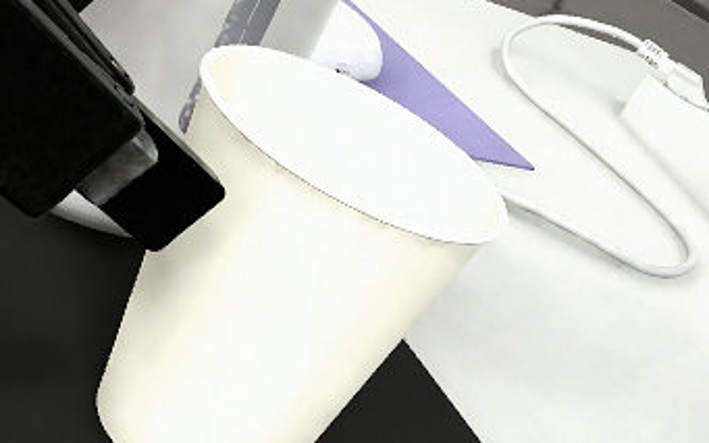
1. Estimate the distance that separates the white paper cup at pixel 302,217 and the spot at 46,240.
0.159 meters
2. 0.48 meters — is the kettle power cord at pixel 601,242 closer than that to the camera? Return a boolean.
false
3. Between the spot at 221,402 and the spot at 612,209, what's closest to the camera?
the spot at 221,402
4. Say the depth of the white paper cup at pixel 302,217.
0.334 meters
5. Please tell me the depth of the spot at 77,132 as seen from the camera.
0.238 meters
6. If I'm looking through this camera, how far away is the spot at 46,240?
0.463 meters
7. Next: the spot at 429,323 or the spot at 678,371, which is closer to the camera?
the spot at 429,323
